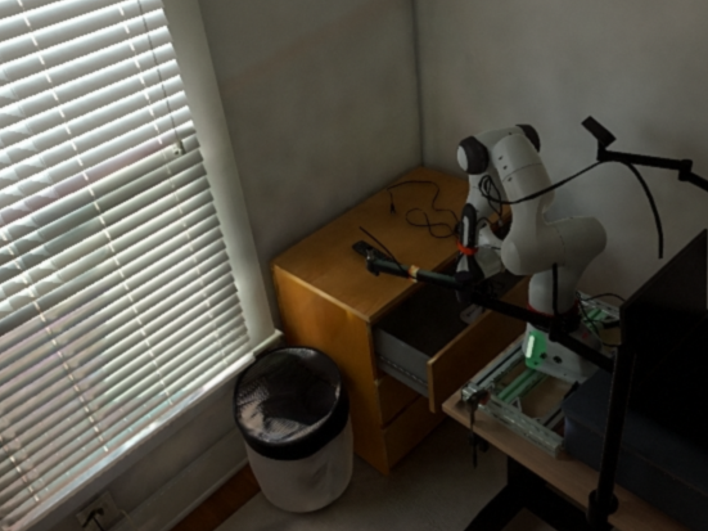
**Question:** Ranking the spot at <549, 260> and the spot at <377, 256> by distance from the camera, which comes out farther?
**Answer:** the spot at <377, 256>

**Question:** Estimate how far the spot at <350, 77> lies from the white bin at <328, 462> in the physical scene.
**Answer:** 1.31 meters

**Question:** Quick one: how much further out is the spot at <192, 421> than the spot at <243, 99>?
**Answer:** 0.31 meters

